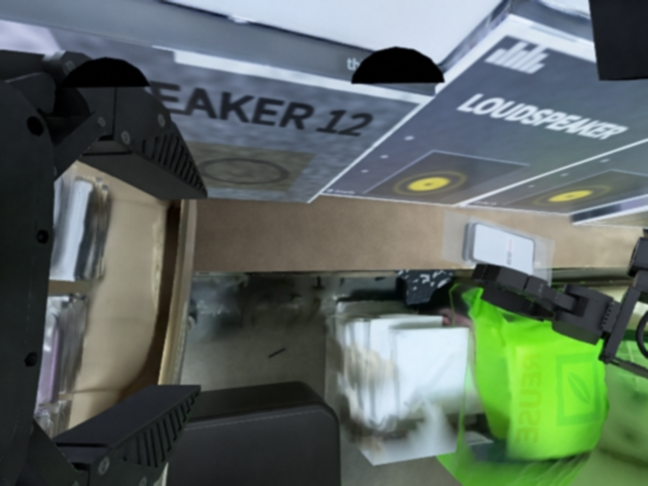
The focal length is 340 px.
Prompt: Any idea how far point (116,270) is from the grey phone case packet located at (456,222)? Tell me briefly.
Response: approx 0.586 m

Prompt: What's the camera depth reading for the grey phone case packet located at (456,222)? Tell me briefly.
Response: Around 0.674 m.

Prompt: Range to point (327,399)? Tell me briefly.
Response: 1.120 m or so.

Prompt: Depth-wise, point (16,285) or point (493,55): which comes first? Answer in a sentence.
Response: Point (16,285) is closest.

